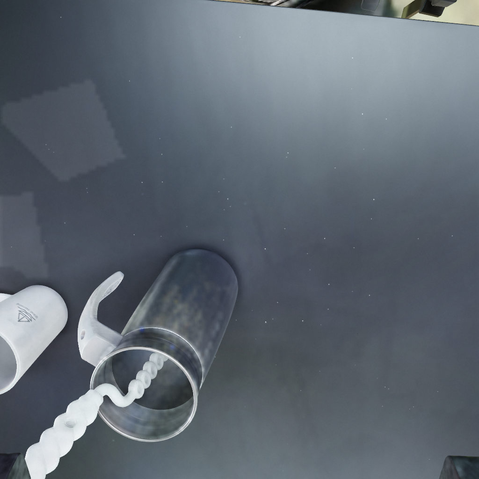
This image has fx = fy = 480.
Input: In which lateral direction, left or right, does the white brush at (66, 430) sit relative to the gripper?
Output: left
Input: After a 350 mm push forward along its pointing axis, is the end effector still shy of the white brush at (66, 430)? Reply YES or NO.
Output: NO
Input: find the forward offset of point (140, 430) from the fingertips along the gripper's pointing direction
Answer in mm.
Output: 191
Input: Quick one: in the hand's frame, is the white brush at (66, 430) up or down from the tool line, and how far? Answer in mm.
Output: down 178
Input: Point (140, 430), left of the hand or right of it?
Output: left
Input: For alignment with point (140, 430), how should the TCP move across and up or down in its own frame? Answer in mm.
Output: left 77, down 222
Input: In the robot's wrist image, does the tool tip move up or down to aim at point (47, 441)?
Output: down
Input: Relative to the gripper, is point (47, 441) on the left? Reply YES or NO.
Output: YES
